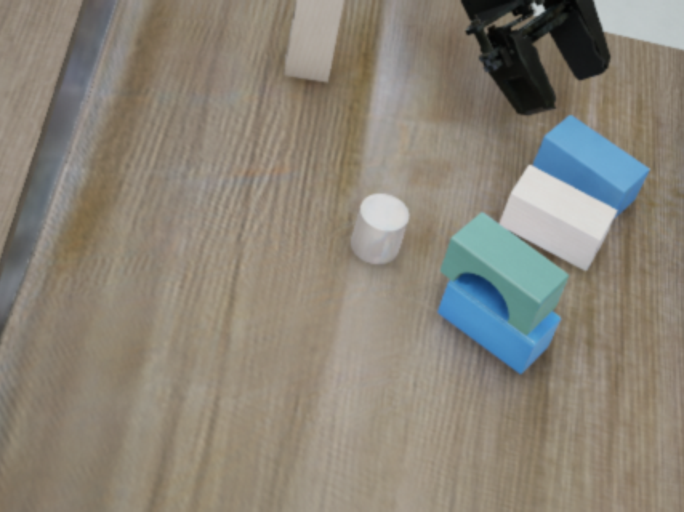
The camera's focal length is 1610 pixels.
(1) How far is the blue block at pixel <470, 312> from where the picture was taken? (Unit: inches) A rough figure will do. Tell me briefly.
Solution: Maybe 35 in.
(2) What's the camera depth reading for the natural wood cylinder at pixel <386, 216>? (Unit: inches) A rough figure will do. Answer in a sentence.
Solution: I'd say 36 in.
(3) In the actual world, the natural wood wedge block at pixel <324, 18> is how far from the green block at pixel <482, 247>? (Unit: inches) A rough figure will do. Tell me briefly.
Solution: Close to 8 in.
